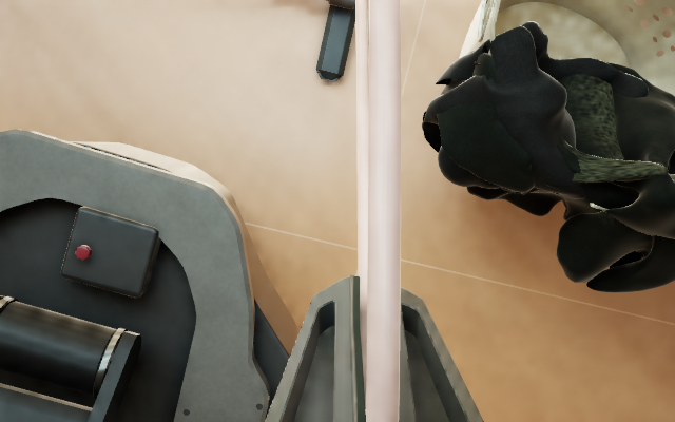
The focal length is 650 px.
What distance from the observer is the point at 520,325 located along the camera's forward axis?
1.033 m

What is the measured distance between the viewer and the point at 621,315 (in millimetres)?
1039

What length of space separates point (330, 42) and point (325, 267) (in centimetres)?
33.8

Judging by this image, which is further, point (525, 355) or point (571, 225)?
point (525, 355)

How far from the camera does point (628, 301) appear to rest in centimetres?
103.7

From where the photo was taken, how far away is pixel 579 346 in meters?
1.041

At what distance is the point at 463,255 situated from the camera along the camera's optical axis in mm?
1018

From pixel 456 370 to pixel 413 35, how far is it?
0.933 m

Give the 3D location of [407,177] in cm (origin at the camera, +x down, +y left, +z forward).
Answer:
(-5.1, -10.7, 100.2)

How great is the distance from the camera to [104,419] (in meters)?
0.656

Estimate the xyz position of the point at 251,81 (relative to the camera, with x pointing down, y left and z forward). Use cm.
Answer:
(-19.3, 12.8, 97.8)

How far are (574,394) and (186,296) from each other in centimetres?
65.8

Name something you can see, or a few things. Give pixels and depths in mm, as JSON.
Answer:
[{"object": "wire hanger", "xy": [383, 292], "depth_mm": 72}, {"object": "black shirt", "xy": [523, 109], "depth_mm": 641}, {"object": "clothes rack", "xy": [343, 34], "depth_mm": 959}]

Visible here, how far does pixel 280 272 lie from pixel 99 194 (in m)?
0.362

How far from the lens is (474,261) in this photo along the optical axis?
1020 mm

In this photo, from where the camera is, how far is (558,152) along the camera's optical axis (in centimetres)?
66.9

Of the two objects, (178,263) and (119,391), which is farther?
(178,263)

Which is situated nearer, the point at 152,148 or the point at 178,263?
the point at 178,263
